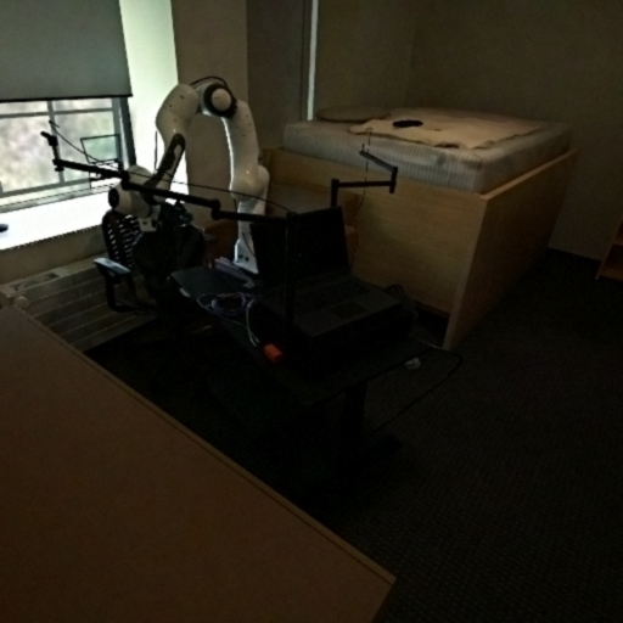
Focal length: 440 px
The office chair at (132,303) sits 2.2 m from the camera.
Looking at the spot at (576,525) and the spot at (93,313), the camera sits closer to the spot at (576,525).
The image puts the spot at (336,399) at a depth of 2.3 m.
